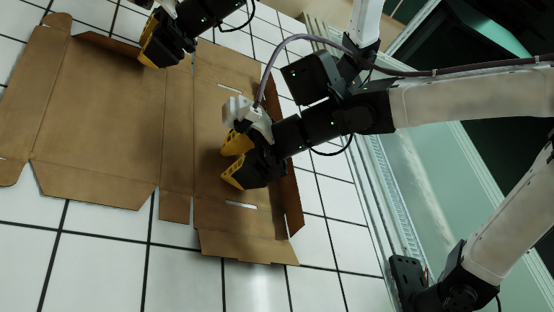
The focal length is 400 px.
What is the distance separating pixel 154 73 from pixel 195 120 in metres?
0.115

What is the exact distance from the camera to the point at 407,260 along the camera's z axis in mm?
707

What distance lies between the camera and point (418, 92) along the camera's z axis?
48.2cm

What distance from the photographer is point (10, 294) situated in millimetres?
390

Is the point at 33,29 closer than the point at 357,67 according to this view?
Yes

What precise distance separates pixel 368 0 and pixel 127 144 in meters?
0.542

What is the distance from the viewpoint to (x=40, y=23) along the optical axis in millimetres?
635

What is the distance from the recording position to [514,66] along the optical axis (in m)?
0.448

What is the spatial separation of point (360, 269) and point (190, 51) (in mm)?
453

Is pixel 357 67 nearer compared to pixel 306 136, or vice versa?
pixel 306 136

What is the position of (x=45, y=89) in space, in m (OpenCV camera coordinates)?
(-0.324, -0.092, 0.557)

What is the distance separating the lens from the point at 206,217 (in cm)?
56.5

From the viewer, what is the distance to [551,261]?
5.738 ft

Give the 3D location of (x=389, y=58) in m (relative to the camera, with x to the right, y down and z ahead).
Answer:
(0.392, -0.337, 1.385)

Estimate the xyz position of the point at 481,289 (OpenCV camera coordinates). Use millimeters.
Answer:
(279, 182, 544)

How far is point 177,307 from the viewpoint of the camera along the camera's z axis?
0.466m

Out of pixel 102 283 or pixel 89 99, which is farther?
pixel 89 99

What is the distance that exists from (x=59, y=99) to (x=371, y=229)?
55.7 cm

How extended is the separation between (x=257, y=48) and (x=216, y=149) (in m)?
0.385

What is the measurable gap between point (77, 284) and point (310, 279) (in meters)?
0.316

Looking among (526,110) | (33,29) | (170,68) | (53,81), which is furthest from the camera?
(170,68)

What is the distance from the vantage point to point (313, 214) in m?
0.688

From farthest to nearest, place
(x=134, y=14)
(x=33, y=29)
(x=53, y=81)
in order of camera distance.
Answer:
(x=134, y=14) > (x=33, y=29) > (x=53, y=81)
